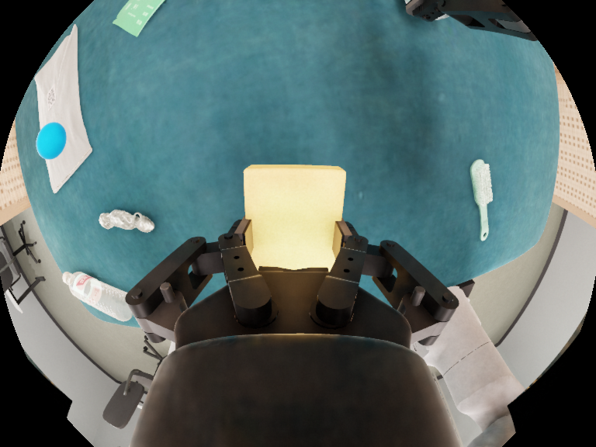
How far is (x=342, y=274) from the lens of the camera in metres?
0.076

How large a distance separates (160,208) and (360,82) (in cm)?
29.8

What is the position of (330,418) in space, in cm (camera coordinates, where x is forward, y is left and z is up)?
(1.6, -0.4, -2.3)

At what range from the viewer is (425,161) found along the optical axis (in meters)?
0.227

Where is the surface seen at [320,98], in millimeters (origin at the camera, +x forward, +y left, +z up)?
(197, -25, 136)

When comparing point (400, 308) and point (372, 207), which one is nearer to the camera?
point (400, 308)

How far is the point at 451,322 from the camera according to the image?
0.270 meters

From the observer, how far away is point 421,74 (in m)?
0.178

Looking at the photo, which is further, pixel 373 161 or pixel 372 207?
pixel 372 207

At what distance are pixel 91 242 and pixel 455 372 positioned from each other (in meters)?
0.692

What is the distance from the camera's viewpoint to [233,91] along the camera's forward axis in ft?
0.621

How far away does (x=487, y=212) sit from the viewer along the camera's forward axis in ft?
0.861

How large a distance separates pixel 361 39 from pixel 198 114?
0.679ft

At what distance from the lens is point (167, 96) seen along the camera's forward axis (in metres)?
0.182

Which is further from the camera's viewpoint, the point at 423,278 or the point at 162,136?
the point at 162,136

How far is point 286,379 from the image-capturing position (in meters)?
0.022

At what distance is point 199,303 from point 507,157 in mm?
455
